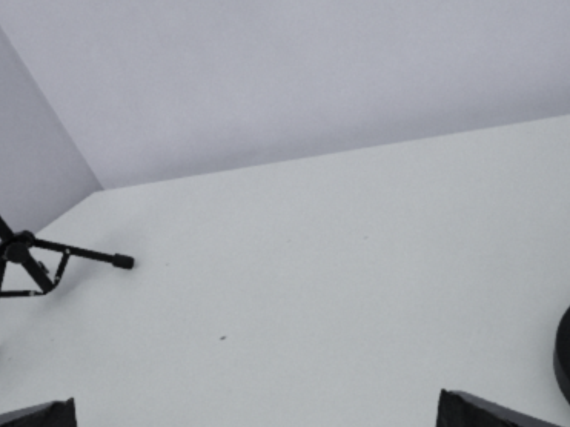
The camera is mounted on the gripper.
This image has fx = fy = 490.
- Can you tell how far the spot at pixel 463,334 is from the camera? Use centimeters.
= 26.9
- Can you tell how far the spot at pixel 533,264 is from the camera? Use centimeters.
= 29.7
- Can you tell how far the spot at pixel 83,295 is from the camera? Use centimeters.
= 51.9
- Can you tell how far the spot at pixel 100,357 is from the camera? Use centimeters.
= 39.5
